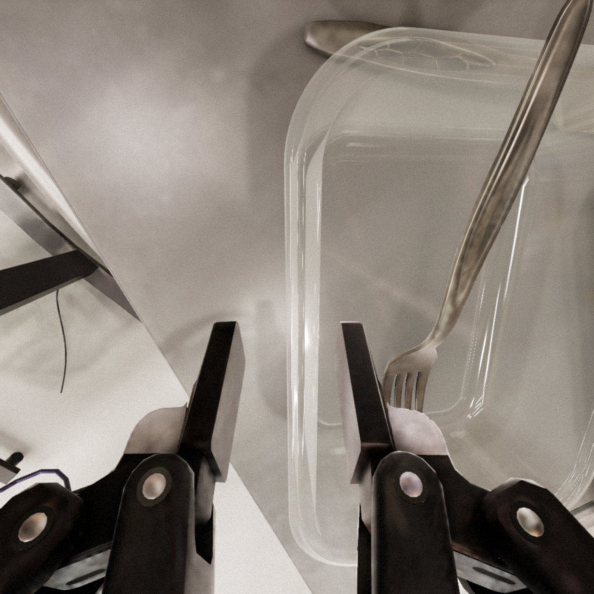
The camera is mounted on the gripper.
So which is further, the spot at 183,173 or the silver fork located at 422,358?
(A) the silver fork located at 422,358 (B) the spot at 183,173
(A)
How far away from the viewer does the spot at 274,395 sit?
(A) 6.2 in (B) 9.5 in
(A)
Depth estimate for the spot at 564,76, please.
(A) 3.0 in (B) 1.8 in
(A)
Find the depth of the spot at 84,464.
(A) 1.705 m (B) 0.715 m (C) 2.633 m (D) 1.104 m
(D)
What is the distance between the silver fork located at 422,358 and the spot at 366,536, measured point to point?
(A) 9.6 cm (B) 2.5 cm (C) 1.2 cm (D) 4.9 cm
(A)
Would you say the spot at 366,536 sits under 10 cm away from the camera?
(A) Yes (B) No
(A)
